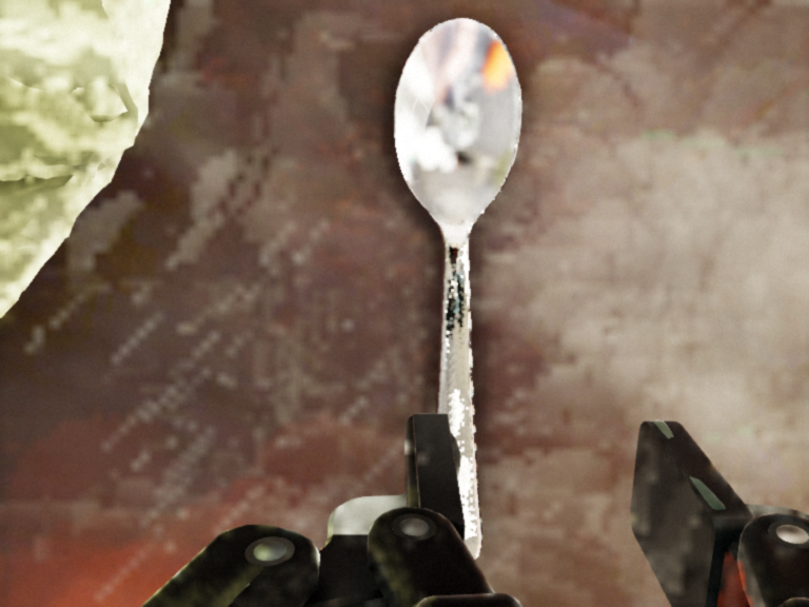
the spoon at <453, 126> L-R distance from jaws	left by 1.0 centimeters
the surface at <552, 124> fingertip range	9.6 centimeters
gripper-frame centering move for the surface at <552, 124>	right by 1.5 centimeters / up by 5.2 centimeters
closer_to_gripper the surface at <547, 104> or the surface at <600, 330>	the surface at <600, 330>
